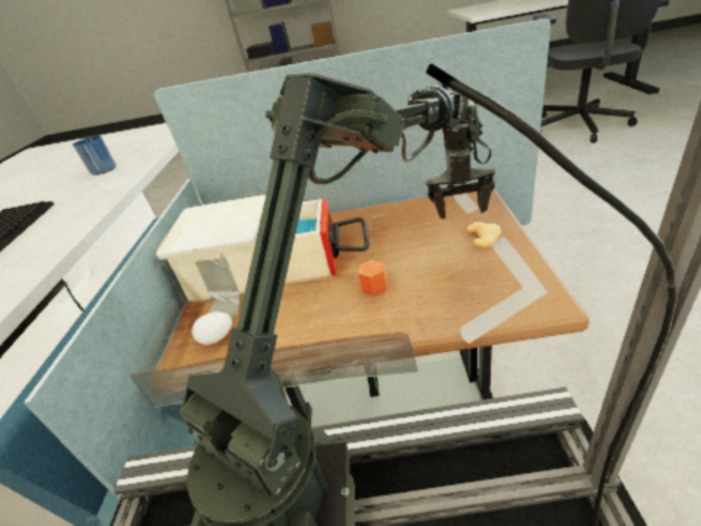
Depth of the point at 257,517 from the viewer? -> 294 mm.
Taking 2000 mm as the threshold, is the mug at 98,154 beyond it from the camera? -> No.
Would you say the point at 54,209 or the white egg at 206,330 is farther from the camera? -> The point at 54,209.
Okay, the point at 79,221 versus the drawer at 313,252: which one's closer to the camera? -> The drawer at 313,252.
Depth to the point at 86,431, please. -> 457 mm.
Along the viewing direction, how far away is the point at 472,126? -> 520 mm.
